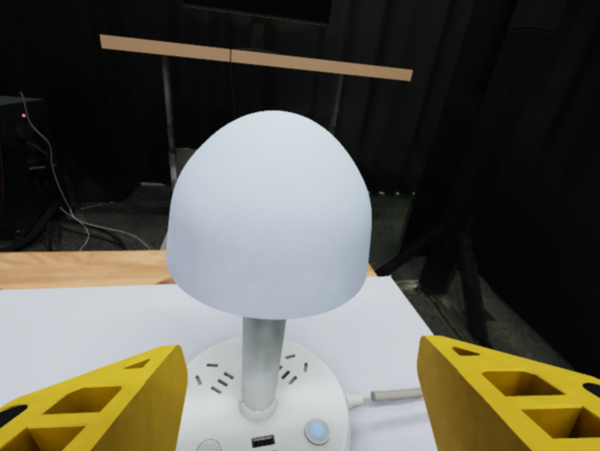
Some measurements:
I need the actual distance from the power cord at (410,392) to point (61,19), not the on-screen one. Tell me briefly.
Roughly 1.87 m in a straight line.

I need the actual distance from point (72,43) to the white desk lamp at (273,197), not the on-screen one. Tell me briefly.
Roughly 1.83 m in a straight line.

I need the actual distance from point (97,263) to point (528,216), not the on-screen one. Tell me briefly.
Roughly 1.44 m in a straight line.

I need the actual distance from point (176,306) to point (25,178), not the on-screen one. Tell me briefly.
Roughly 1.49 m in a straight line.

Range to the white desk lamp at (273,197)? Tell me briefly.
0.10 m or so.

